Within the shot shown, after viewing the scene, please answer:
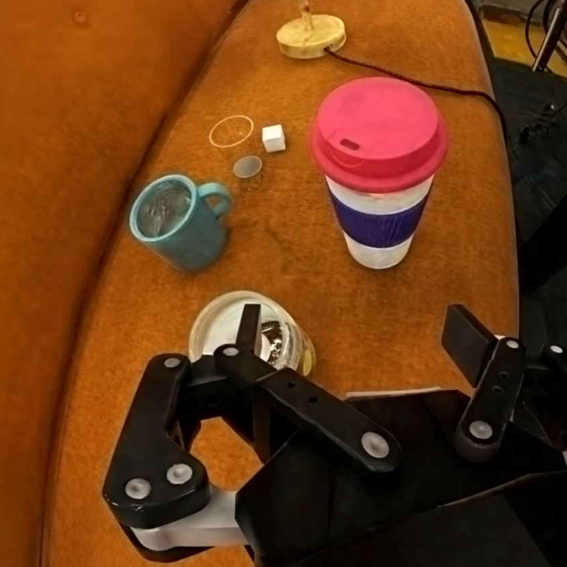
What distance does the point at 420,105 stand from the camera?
7.91 inches

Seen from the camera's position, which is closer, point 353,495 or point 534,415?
point 353,495

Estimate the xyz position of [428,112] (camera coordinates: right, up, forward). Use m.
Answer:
(0.091, 0.110, 0.197)

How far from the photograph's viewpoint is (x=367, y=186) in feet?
0.690

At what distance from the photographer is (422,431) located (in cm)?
7.7

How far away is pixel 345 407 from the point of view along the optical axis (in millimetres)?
79

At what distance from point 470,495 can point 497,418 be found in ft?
0.069

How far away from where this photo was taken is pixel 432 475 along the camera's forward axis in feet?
0.211

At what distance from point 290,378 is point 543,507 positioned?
0.068 metres

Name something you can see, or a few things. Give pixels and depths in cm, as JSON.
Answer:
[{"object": "pink lid", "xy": [359, 124], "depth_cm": 20.9}, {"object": "teal mug", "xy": [190, 224], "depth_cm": 34.0}, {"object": "white block", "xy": [275, 133], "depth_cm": 43.0}, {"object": "table lamp", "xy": [309, 38], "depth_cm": 49.4}, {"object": "dark brown lamp cord", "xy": [425, 85], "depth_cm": 42.9}]

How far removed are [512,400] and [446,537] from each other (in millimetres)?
60

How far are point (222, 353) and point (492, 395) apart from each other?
0.260 ft

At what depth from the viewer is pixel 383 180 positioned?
0.681 feet

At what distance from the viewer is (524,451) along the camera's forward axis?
0.067 meters

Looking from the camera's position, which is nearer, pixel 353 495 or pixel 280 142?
pixel 353 495

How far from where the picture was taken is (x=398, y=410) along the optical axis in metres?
0.086

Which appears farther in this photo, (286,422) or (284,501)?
(286,422)

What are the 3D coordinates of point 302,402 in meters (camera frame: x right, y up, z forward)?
(0.004, -0.028, 0.081)
